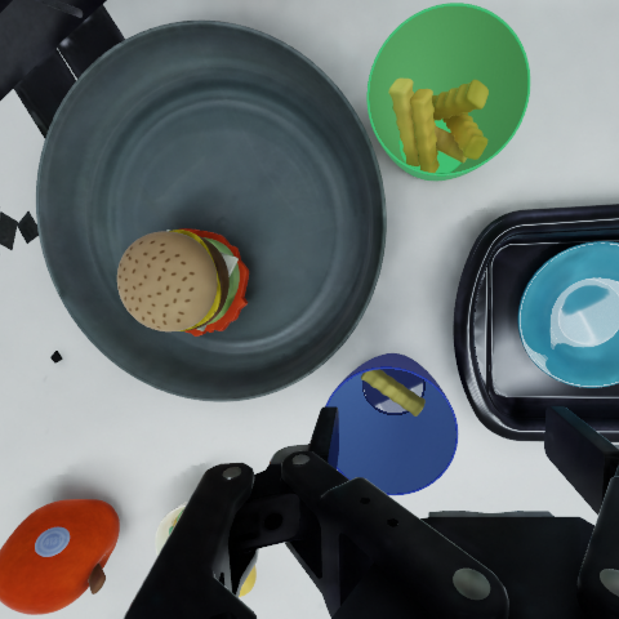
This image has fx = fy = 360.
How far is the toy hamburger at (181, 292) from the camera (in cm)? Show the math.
True size ≈ 6.7 cm
Edges: (180, 331), (185, 228)
Size in pixels = √((185 − 180)² + (331 − 228)²) = 103 px
Depth = focal length × true size ÷ size in pixels = 360 × 6.7 ÷ 103 = 23.4 cm
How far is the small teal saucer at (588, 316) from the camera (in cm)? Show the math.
True size ≈ 10.0 cm
Edges: (596, 241), (596, 388)
Size in pixels = 388 − 241 = 147 px
Depth = focal length × true size ÷ size in pixels = 360 × 10.0 ÷ 147 = 24.5 cm
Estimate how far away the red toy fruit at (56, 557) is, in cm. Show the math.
True size ≈ 7.8 cm
Edges: (35, 510), (76, 599)
Size in pixels = √((76 − 35)² + (599 − 510)²) = 98 px
Depth = focal length × true size ÷ size in pixels = 360 × 7.8 ÷ 98 = 28.7 cm
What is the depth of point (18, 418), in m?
0.33
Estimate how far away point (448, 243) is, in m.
0.26
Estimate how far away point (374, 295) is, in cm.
27.6
